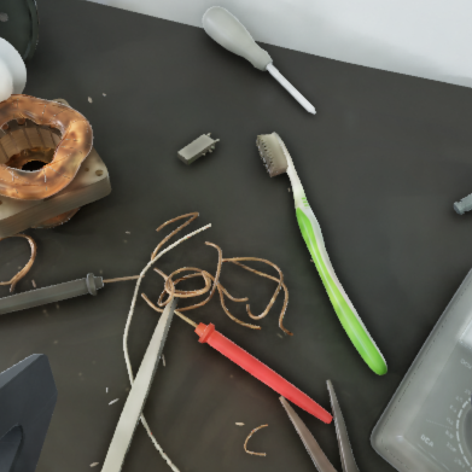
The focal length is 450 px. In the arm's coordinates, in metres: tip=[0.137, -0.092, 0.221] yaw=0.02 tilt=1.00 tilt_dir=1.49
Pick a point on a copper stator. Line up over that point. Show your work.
Copper stator: pixel (70, 147)
Spot straight below the gripper: (217, 434)
Offset right in the image ≈ -0.102 m
Offset up in the image ≈ 0.154 m
Image right, in the arm's axes = (cos(yaw), sin(yaw)) = (cos(0.02), sin(0.02)) = (1.000, 0.020)
Image up, in the arm's axes = (-sin(yaw), cos(yaw)) = (-0.020, 1.000)
Move = offset right × image right + offset up × image up = -0.102 × (1.000, 0.020) + 0.154 × (-0.020, 1.000) = (-0.105, 0.152) m
New position = tip + move = (0.137, -0.092) + (-0.105, 0.152) = (0.032, 0.060) m
Length of the move = √((-0.105)² + 0.152²) = 0.185 m
Lined up before the move (within 0.02 m)? 0.185 ≥ 0.02, so no
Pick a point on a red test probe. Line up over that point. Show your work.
Red test probe: pixel (214, 342)
Spot straight below the gripper: (217, 434)
Offset right in the image ≈ -0.005 m
Offset up in the image ≈ 0.049 m
Image right, in the arm's axes = (cos(yaw), sin(yaw)) = (cos(0.02), sin(0.02)) = (1.000, 0.020)
Image up, in the arm's axes = (-sin(yaw), cos(yaw)) = (-0.020, 1.000)
Move = offset right × image right + offset up × image up = -0.005 × (1.000, 0.020) + 0.049 × (-0.020, 1.000) = (-0.006, 0.049) m
New position = tip + move = (0.137, -0.092) + (-0.006, 0.049) = (0.131, -0.043) m
Length of the move = √((-0.006)² + 0.049²) = 0.049 m
Lined up before the move (within 0.02 m)? 0.049 ≥ 0.02, so no
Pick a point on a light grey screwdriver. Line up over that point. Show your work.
Light grey screwdriver: pixel (246, 48)
Spot straight below the gripper: (217, 434)
Offset right in the image ≈ 0.007 m
Offset up in the image ≈ 0.305 m
Image right, in the arm's axes = (cos(yaw), sin(yaw)) = (cos(0.02), sin(0.02)) = (1.000, 0.020)
Image up, in the arm's axes = (-sin(yaw), cos(yaw)) = (-0.020, 1.000)
Move = offset right × image right + offset up × image up = 0.007 × (1.000, 0.020) + 0.305 × (-0.020, 1.000) = (0.001, 0.305) m
New position = tip + move = (0.137, -0.092) + (0.001, 0.305) = (0.138, 0.213) m
Length of the move = √(0.001² + 0.305²) = 0.305 m
Lined up before the move (within 0.02 m)? 0.305 ≥ 0.02, so no
